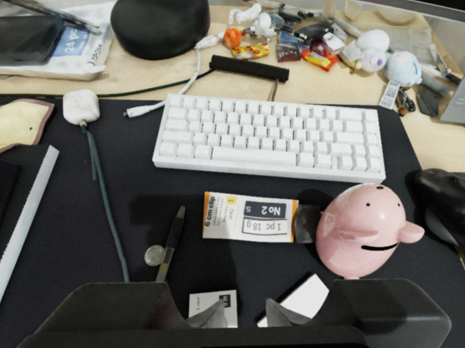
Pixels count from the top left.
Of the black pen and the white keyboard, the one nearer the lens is the black pen.
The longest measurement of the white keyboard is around 31.4 centimeters.
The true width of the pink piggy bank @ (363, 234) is 9.9 centimeters.
